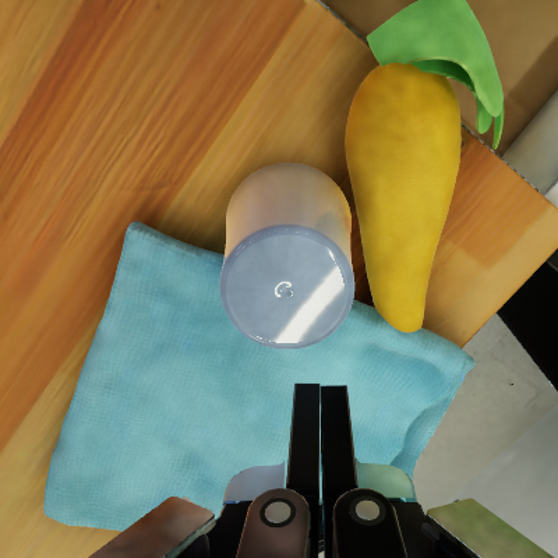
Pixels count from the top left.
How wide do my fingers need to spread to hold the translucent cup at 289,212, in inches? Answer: 1.4 inches
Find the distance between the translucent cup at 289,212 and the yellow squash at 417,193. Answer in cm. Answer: 4.4 centimetres
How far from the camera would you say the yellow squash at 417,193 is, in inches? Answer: 6.9 inches
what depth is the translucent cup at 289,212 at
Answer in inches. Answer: 6.3 inches
